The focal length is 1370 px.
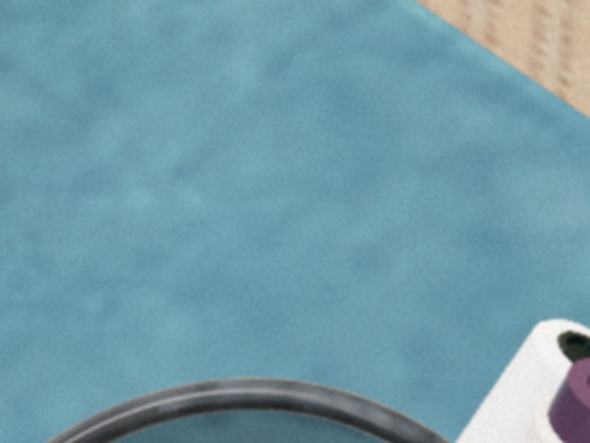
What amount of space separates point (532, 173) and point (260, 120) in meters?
0.075

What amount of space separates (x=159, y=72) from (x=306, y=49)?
43 millimetres

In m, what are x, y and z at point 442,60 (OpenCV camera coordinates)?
(0.041, -0.045, 0.386)

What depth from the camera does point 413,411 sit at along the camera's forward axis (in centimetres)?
31.0

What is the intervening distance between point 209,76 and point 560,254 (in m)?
0.114

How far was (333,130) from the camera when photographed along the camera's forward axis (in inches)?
14.61

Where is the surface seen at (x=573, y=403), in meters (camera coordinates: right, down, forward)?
(0.029, 0.019, 0.145)

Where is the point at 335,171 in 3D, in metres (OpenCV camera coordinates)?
(0.011, -0.013, 0.361)

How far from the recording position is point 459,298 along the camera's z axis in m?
0.330

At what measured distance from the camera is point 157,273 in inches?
13.48

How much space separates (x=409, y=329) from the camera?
1.067 ft

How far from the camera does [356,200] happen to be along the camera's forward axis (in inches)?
13.92

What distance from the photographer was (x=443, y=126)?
1.211ft

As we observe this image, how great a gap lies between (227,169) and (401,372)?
0.080 metres

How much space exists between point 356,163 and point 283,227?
29 mm

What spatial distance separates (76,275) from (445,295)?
0.092 metres

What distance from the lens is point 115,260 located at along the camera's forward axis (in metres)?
0.346

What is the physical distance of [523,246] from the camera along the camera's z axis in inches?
13.36
